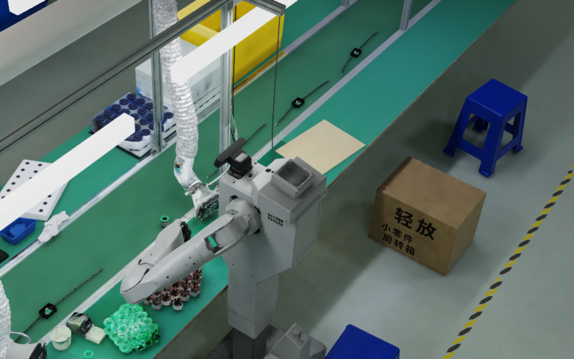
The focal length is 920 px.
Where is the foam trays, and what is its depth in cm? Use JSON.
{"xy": [132, 146], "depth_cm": 477.8}
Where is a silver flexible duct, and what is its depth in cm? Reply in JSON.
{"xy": [186, 150], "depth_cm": 432.4}
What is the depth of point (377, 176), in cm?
596.0
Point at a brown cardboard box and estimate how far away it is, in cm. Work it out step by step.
Position in the image: (418, 203)
Opposite edges: (405, 255), (444, 172)
Size in pixels = sqrt((444 - 405)^2 + (255 - 172)^2) = 92 px
True size: about 53.9 cm
Depth = focal length * true size / size in pixels = 920 * 53.9 / 92 = 539.0 cm
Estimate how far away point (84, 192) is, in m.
4.571
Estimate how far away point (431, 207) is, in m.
5.208
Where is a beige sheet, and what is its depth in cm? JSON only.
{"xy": [328, 145], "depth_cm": 495.9}
